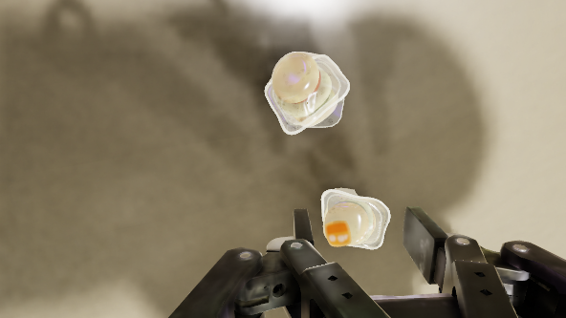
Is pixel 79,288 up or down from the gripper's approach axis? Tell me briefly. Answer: It's down in the gripper's frame.
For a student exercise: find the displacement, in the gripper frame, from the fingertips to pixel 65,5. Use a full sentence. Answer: Shift 13.8 cm to the left, 10.4 cm up and 2.8 cm forward.
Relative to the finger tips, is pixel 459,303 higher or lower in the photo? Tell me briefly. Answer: Pixel 459,303 is lower in the photo.
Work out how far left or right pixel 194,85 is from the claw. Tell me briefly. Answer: Around 8.1 cm to the left.
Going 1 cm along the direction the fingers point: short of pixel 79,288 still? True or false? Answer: true
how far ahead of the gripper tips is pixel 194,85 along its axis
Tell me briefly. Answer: That'd be 2.8 cm.
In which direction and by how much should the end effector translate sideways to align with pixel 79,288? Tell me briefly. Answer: 16.5 cm to the left, more or less.
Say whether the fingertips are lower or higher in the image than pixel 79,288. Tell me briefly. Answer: In the image, the fingertips appear higher than pixel 79,288.
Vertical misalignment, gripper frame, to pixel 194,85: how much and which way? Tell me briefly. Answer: About 6.8 cm up.
